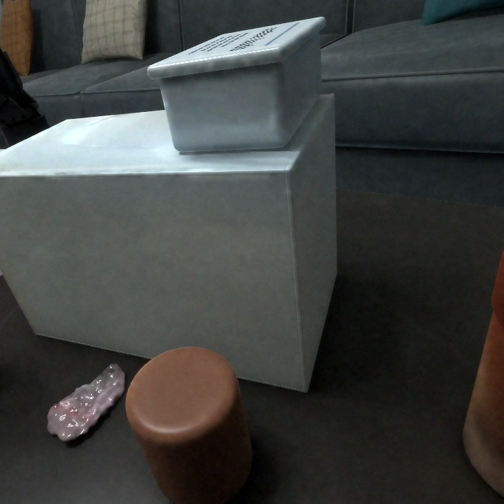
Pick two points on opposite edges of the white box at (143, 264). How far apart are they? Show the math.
Real size: about 14.6 cm
Edge pixels: (141, 112), (145, 358)
Apparent size = sqrt((145 - 141)^2 + (358 - 112)^2) = 246 px
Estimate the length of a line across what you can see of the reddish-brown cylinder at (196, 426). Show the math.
Real size: about 4.2 cm
Edge pixels: (136, 439), (245, 416)
Apparent size = sqrt((245 - 136)^2 + (439 - 416)^2) = 111 px
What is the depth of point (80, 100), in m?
1.480
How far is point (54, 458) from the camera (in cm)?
19.5
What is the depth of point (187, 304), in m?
0.197
